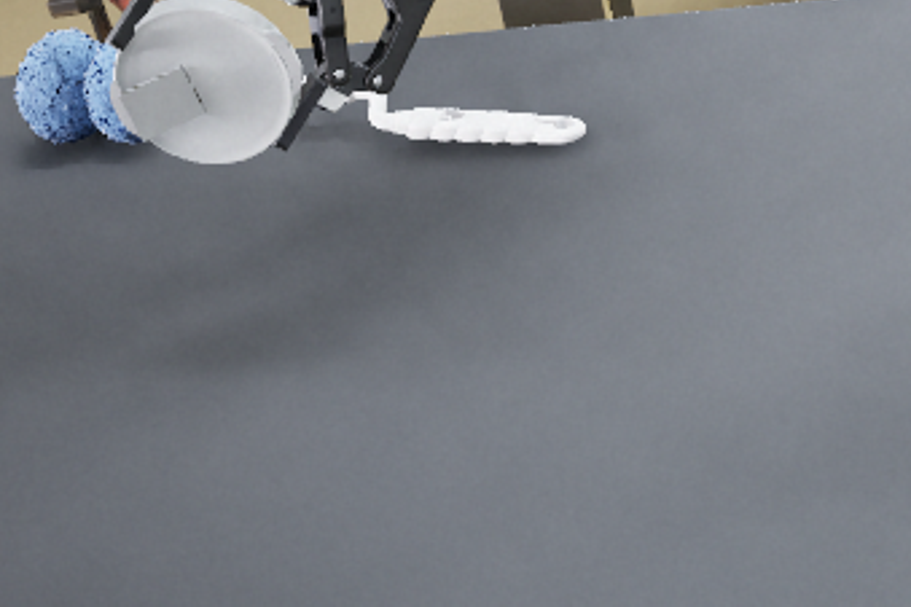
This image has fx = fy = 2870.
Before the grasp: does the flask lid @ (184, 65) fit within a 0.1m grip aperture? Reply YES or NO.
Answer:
YES
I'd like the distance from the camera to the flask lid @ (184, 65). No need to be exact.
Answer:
Around 1.3m.
